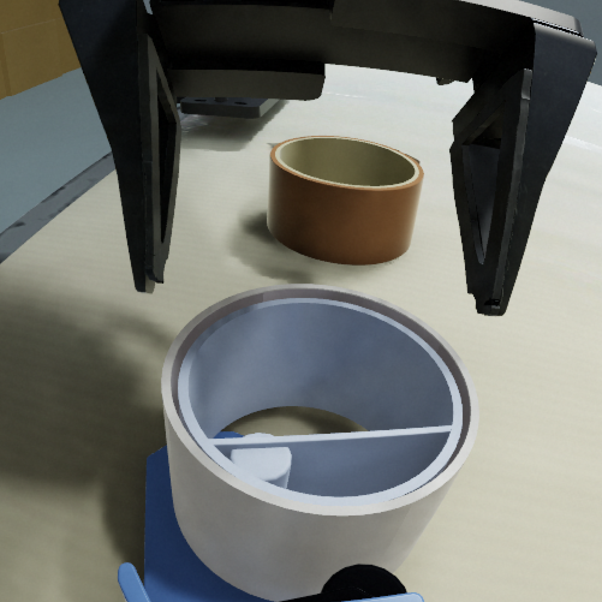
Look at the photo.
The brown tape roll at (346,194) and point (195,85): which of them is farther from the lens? the brown tape roll at (346,194)
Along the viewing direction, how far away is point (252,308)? 0.153 m
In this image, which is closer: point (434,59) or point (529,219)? point (529,219)
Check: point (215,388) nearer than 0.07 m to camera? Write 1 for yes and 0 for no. 0
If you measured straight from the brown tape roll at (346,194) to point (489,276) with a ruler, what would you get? 0.126 m
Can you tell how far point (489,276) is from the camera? 0.139 m
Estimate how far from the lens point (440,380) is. 0.140 m
